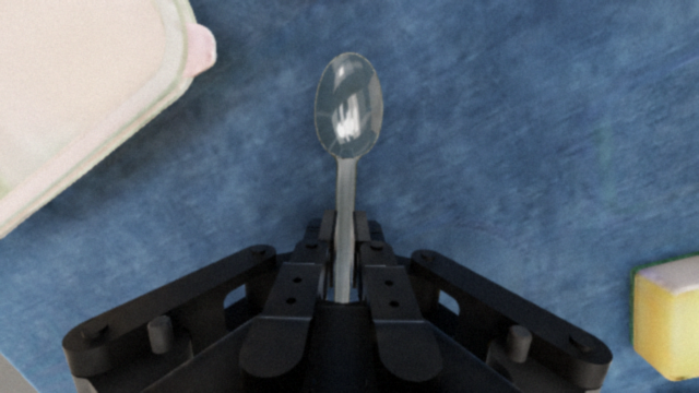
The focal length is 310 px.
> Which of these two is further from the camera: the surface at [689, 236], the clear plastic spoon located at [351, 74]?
the surface at [689, 236]
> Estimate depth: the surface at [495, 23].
6.2 in
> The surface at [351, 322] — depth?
3.1 in
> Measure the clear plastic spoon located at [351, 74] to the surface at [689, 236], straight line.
9.3 in
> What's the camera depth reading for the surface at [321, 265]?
3.7 in
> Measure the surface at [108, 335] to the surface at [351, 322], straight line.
2.2 in
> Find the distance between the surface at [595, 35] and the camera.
6.3 in
